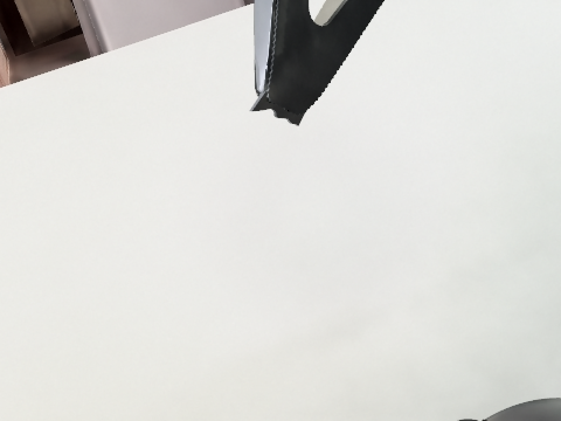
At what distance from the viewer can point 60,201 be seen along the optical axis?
582 millimetres

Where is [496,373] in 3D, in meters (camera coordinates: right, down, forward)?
(0.061, 0.046, 0.421)

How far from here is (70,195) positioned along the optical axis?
0.583m

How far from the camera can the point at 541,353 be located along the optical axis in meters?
0.423

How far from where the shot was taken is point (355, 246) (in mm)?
497

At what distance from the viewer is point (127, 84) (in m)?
0.654

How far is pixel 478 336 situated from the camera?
43.8 cm

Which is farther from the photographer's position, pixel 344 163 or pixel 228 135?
pixel 228 135

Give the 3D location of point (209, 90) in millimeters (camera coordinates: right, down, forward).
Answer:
(-30, -51, 628)

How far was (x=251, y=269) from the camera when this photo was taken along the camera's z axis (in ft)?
1.650

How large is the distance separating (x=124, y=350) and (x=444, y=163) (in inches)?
5.23

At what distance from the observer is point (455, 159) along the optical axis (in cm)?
52.6

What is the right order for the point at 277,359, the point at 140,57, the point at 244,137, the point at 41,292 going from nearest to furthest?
the point at 277,359
the point at 41,292
the point at 244,137
the point at 140,57

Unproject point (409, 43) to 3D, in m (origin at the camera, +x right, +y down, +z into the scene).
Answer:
(0.054, -0.069, 0.614)

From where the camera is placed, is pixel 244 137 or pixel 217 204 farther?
pixel 244 137

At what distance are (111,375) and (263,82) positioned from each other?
18.5 cm

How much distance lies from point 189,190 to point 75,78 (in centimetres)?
14.1

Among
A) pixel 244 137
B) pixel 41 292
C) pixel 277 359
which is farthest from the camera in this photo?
pixel 244 137

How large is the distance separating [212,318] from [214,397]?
0.042 m

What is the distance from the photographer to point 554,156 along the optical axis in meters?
0.510

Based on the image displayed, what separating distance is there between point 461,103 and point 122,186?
5.31 inches

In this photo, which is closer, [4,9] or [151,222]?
[151,222]
